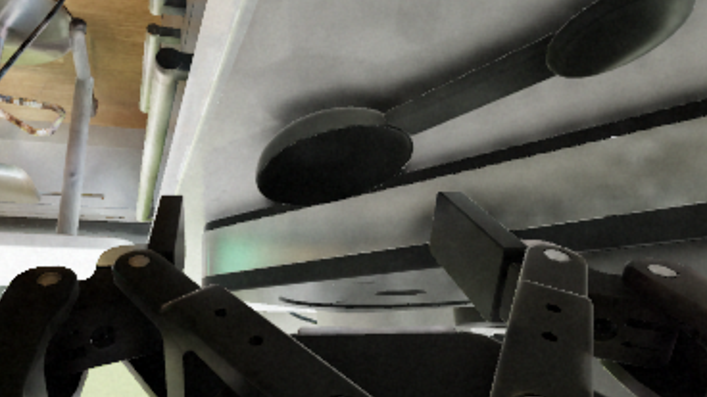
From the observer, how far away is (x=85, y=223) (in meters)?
1.802

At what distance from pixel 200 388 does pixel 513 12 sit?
108mm

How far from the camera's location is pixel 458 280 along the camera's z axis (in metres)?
0.156

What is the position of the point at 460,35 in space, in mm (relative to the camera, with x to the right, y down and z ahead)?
(23, -41, 132)

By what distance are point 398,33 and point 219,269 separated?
0.567 ft

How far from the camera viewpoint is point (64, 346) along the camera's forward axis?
93 millimetres

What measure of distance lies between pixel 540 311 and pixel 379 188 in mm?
130

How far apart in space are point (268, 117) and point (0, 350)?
10.9 centimetres

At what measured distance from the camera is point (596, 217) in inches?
7.31

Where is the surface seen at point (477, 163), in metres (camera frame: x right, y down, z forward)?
(0.041, -0.014, 0.207)

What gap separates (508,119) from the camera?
18.6 centimetres

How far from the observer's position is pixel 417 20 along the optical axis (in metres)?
0.123

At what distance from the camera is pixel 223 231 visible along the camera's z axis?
261 millimetres

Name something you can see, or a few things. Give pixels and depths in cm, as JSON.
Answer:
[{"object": "black measuring spoon", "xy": [615, 39], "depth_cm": 13.1}]

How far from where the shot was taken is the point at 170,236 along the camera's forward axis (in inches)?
4.63
